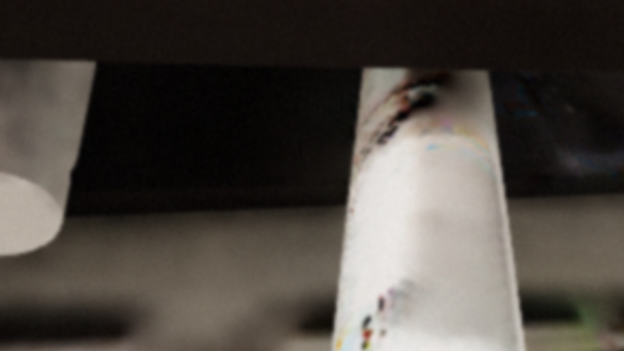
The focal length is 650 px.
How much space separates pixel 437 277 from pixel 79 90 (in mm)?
116

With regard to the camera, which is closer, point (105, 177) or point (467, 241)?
point (467, 241)

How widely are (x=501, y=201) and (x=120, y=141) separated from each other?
12.9 centimetres

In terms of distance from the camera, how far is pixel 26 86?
150 millimetres

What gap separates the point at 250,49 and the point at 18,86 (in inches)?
3.32

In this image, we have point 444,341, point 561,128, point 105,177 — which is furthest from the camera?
point 561,128

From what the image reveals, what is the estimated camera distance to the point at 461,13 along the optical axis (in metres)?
0.084

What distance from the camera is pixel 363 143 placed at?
10.3 cm

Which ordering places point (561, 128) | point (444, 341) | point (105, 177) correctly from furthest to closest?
1. point (561, 128)
2. point (105, 177)
3. point (444, 341)

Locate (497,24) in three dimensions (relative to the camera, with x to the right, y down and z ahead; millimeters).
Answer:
(26, -21, 86)

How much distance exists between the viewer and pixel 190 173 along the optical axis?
0.185m

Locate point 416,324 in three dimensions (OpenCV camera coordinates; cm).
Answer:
(1.2, 1.7, 7.2)

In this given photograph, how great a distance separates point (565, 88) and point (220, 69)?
126mm

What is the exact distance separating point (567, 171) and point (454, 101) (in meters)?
0.115

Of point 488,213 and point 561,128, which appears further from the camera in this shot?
point 561,128

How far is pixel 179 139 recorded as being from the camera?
0.195 meters

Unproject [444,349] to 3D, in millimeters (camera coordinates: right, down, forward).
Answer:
(15, 19, 70)

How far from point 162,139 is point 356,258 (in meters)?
0.121

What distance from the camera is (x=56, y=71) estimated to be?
0.158 m

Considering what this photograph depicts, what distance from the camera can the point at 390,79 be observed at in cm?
10.8

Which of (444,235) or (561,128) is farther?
(561,128)

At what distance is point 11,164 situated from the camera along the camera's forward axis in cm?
13.4

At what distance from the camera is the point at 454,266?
77 mm
